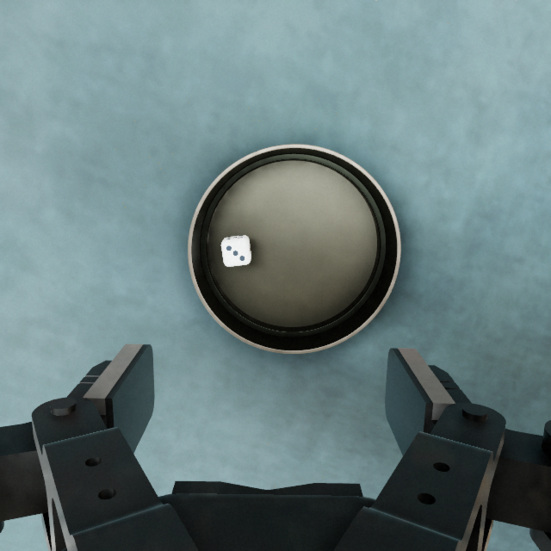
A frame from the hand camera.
vertical offset, wrist-cam image, gripper line to the white die
I need it in millimeters.
Up by 27 mm.
Tell me the sideways offset of the spot at (x=299, y=114) relative to the end effector. I need it in millimeters.
Right by 11 mm.
To grab the white die, do I steer left or right?
Left.
What distance along the pointing axis separates the jaws from the white die (millimeters)?
61 mm.
What translation, sideways and vertical only, points the jaws at the spot at (x=409, y=95) (millimeters)?
Right by 55 mm; up by 86 mm.
How far forward is the spot at (x=299, y=114), measured from the fingertips along where the gripper points (millimeters)?
76 mm.
